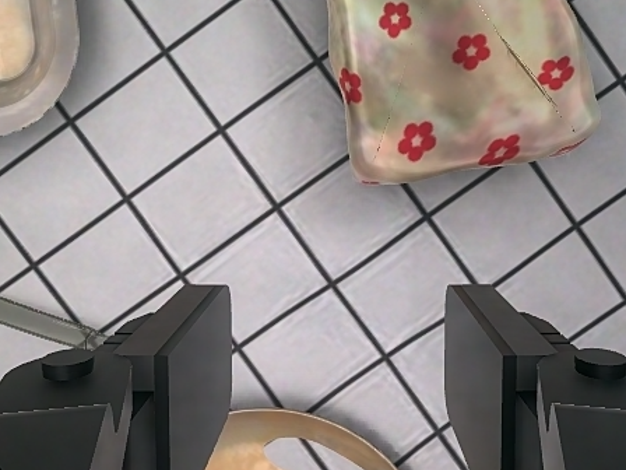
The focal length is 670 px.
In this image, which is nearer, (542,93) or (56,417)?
(56,417)

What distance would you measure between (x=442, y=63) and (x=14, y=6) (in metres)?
0.167

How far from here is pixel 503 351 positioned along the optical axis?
76 mm

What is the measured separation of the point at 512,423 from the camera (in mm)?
76

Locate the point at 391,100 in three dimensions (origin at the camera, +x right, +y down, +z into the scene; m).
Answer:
(0.027, -0.047, 0.226)

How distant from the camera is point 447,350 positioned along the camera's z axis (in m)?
0.111

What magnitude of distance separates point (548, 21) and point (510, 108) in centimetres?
3.4

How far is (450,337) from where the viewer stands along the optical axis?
0.108 meters

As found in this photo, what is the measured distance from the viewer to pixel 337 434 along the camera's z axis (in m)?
0.276

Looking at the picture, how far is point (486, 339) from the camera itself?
0.082m

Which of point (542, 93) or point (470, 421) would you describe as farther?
point (542, 93)

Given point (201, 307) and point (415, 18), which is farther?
point (415, 18)

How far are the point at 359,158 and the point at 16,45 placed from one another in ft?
0.471

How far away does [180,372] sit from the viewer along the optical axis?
0.083 meters

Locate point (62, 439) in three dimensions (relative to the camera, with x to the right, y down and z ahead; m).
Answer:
(-0.016, 0.013, 0.044)

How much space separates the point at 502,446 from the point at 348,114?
0.169 meters

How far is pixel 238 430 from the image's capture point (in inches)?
11.06
